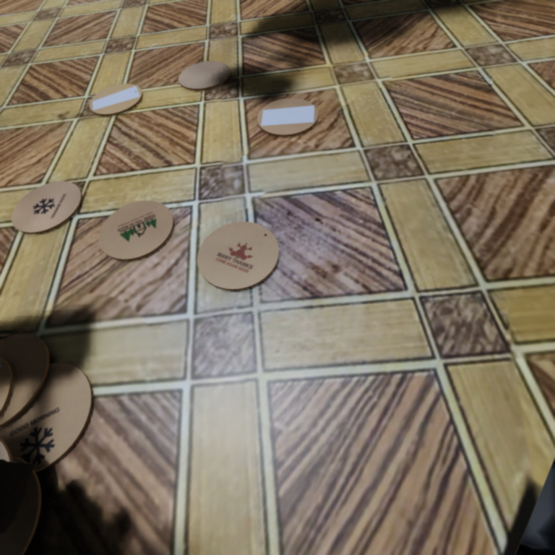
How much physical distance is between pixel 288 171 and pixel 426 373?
170 millimetres

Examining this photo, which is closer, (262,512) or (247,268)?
(262,512)

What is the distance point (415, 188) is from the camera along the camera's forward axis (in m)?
0.230

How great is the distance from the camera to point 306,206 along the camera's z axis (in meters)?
0.231

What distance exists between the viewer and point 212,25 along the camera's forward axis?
1.319 feet

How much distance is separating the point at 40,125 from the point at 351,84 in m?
0.303

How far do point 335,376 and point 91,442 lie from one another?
0.126 metres

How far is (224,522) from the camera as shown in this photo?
0.459ft

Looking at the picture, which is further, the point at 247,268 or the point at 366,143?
the point at 366,143

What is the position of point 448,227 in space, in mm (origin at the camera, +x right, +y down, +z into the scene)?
(110, -32, 210)

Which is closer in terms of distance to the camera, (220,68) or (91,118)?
(91,118)

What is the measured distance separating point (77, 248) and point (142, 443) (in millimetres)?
144

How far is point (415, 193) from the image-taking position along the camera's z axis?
0.228m

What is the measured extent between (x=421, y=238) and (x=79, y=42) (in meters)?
0.482

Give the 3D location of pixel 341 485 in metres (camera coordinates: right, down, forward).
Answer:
(0.028, 0.091, 0.143)

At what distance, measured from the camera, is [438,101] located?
0.918 ft

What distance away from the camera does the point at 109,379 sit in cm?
17.8

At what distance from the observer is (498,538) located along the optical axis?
0.129m

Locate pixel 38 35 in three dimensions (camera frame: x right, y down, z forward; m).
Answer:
(-0.321, -0.326, 0.438)

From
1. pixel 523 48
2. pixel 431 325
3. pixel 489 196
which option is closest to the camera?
pixel 431 325

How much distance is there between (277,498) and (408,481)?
58mm

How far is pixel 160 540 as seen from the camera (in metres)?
0.139

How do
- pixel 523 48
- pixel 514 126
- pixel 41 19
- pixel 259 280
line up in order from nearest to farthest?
pixel 259 280
pixel 514 126
pixel 523 48
pixel 41 19
